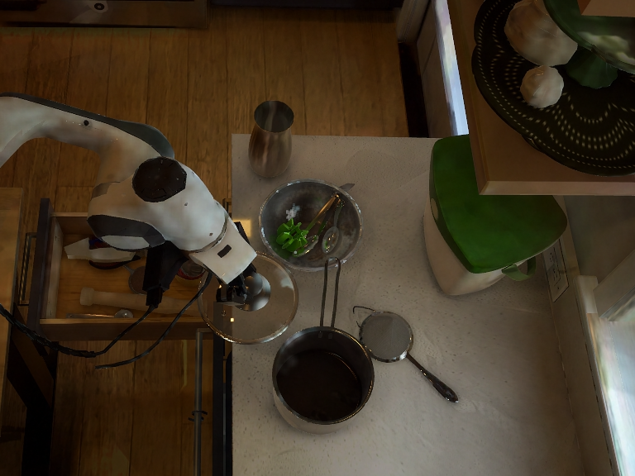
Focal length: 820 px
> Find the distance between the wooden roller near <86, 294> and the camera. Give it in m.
1.79 m
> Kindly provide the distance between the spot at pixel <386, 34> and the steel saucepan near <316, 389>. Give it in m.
1.94 m
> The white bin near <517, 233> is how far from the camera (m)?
1.40 m
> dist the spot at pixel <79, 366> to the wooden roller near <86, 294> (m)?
0.66 m
